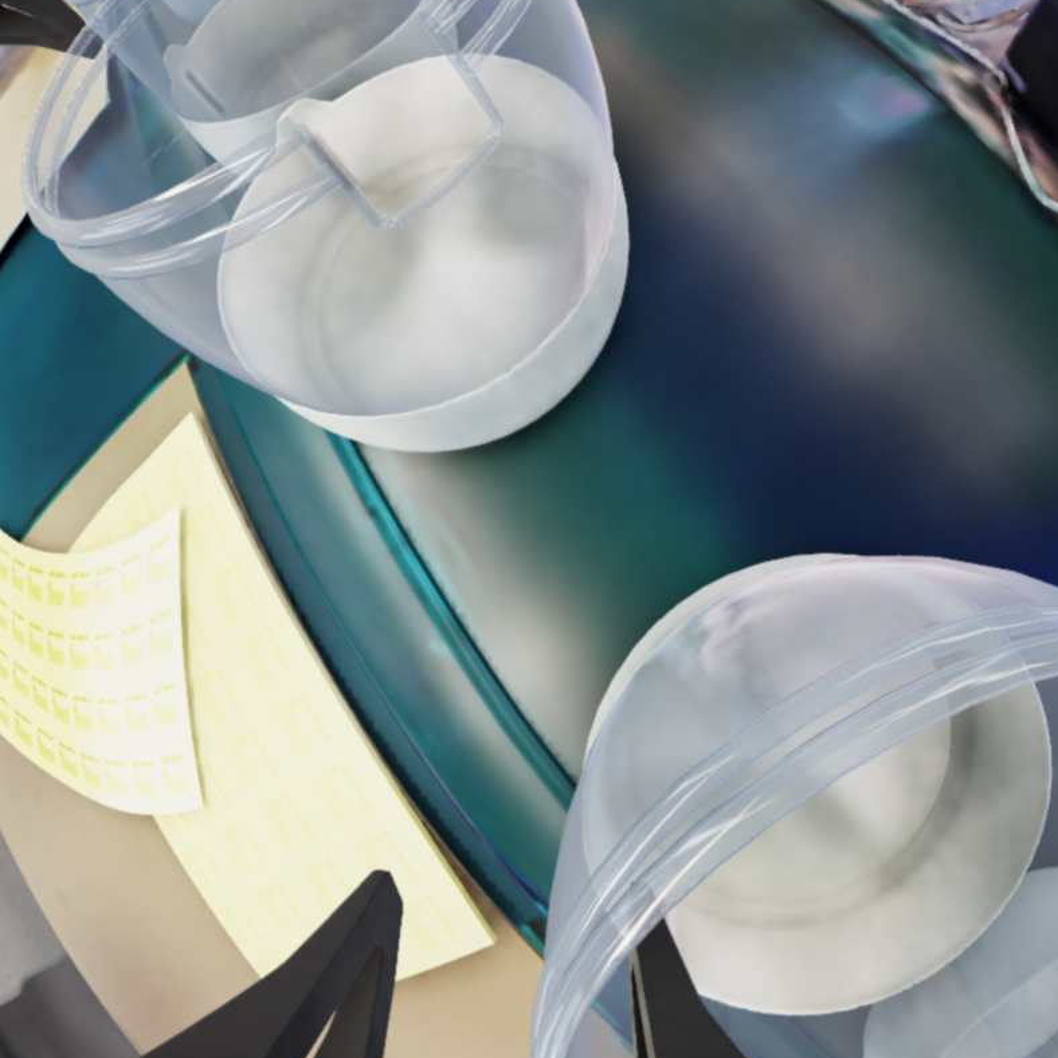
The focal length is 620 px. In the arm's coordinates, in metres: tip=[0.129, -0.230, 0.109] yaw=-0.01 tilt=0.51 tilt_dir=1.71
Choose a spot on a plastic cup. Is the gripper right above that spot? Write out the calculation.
Plastic cup: at (438, 279)
Spot straight below the gripper: (587, 727)
Gap right in the picture: about -0.019 m
Gap up in the picture: about 0.129 m
Picture right, in the arm's axes = (cos(yaw), sin(yaw)) = (cos(-0.01), sin(-0.01)) = (1.000, -0.010)
Picture up, in the arm's axes = (-sin(yaw), cos(yaw)) = (0.010, 1.000)
Move = gap right * picture right + gap up * picture up = -0.019 * (1.000, -0.010) + 0.129 * (0.010, 1.000) = (-0.018, 0.129) m
Target = tip + move = (0.129, -0.230) + (-0.018, 0.129) = (0.111, -0.101) m
Length of the move = sqrt((-0.018)^2 + 0.129^2) = 0.130 m
Lined up (within 0.02 m)? 0.130 >= 0.02, so no
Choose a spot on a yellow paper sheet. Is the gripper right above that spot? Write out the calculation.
Yellow paper sheet: at (69, 616)
Spot straight below the gripper: (587, 727)
Gap right in the picture: about -0.291 m
Gap up in the picture: about 0.027 m
Picture right, in the arm's axes = (cos(yaw), sin(yaw)) = (cos(-0.01), sin(-0.01)) = (1.000, -0.010)
Picture up, in the arm's axes = (-sin(yaw), cos(yaw)) = (0.010, 1.000)
Move = gap right * picture right + gap up * picture up = -0.291 * (1.000, -0.010) + 0.027 * (0.010, 1.000) = (-0.291, 0.030) m
Target = tip + move = (0.129, -0.230) + (-0.291, 0.030) = (-0.162, -0.200) m
Length of the move = sqrt((-0.291)^2 + 0.030^2) = 0.293 m
Lined up (within 0.02 m)? 0.293 >= 0.02, so no
